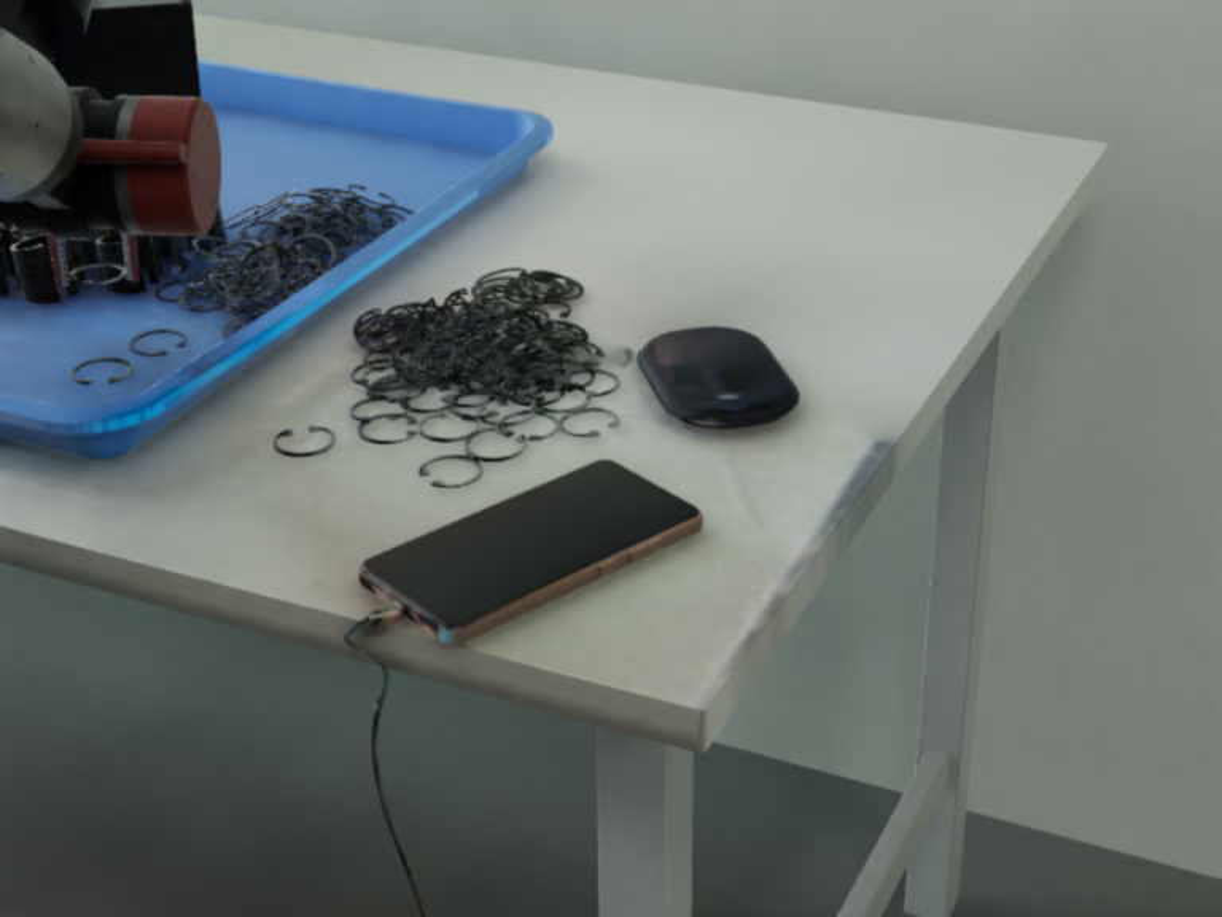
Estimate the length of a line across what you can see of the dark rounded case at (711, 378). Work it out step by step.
Real span ≈ 8.5 cm
Edges: (646, 378), (790, 378)
Apparent span = 790 − 646 = 144 px
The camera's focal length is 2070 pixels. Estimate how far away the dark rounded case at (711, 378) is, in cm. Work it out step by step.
Distance from the camera = focal length × real span / apparent span = 2070 × 8.5 / 144 = 122.2 cm
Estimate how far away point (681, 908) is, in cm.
113.4
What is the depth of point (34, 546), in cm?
108.2
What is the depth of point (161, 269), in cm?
136.0
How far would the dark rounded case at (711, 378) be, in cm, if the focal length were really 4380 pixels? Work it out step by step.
Distance from the camera = focal length × real span / apparent span = 4380 × 8.5 / 144 = 258.5 cm
